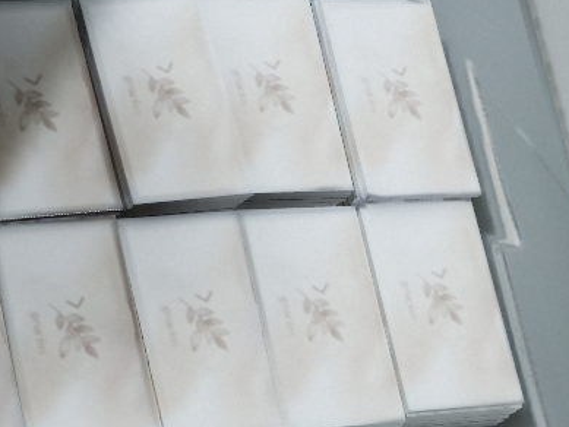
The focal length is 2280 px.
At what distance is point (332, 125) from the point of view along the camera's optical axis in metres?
0.906

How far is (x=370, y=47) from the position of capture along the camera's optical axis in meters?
0.930

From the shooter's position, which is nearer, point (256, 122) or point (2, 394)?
point (2, 394)

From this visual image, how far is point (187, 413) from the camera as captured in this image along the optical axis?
2.727ft

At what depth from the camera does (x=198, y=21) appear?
0.900 metres

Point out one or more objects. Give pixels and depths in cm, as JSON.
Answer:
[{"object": "card", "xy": [27, 65], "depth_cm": 86.3}]

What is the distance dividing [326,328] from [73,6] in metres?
0.159

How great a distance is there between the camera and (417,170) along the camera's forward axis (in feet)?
2.994

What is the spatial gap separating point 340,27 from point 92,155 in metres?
0.130

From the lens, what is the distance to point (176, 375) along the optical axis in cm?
83.6

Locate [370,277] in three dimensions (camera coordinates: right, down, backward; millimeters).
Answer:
(34, 25, -887)

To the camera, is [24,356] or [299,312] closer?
[24,356]

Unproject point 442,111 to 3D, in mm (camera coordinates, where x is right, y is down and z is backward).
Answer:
(64, -41, -930)

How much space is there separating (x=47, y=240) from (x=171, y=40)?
0.103 metres

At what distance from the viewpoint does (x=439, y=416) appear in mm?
879

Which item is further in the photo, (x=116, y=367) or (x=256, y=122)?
(x=256, y=122)

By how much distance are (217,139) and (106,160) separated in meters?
0.047

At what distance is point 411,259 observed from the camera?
35.36 inches
